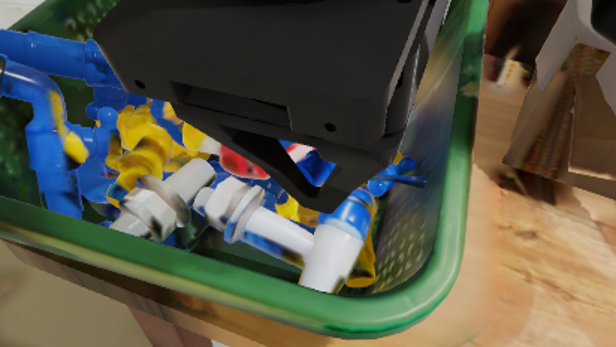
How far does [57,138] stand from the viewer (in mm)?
250

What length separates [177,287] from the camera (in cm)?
17.7

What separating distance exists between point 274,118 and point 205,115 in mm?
22

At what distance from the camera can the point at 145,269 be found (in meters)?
0.175

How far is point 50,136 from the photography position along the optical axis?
0.248 m

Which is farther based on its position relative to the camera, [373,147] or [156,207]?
[156,207]

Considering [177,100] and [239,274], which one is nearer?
[177,100]

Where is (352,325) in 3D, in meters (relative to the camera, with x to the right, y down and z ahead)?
(0.018, 0.061, 0.163)

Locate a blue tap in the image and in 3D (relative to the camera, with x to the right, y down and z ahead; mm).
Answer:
[72, 147], at (-136, -13, 255)

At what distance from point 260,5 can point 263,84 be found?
23mm

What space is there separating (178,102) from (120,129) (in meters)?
0.205

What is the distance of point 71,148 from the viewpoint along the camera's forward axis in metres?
0.255

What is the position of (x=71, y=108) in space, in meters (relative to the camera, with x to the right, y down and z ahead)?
(-0.161, -0.042, 0.305)

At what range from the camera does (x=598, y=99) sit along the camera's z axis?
0.286m

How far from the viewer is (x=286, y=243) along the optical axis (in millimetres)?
230

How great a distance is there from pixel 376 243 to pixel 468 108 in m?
0.102

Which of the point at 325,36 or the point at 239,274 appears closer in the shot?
the point at 325,36

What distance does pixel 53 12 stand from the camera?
0.292 metres
